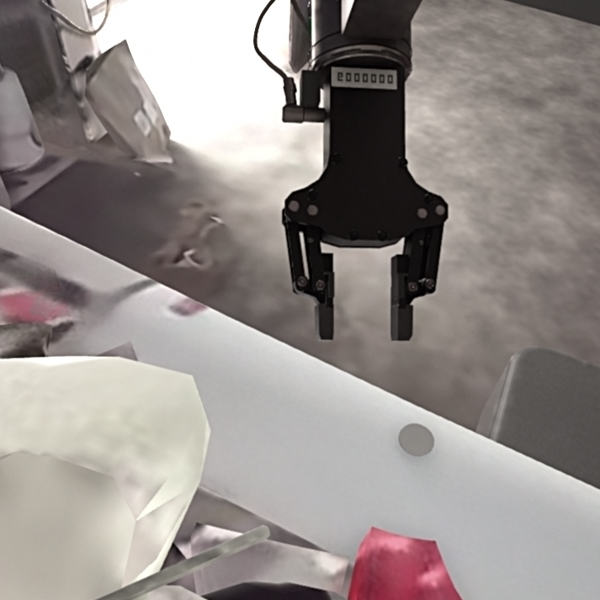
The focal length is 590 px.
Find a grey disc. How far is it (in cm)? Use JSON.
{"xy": [417, 439], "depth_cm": 37.6}
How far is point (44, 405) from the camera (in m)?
0.131
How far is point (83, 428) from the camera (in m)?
0.126
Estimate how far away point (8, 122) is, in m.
1.471
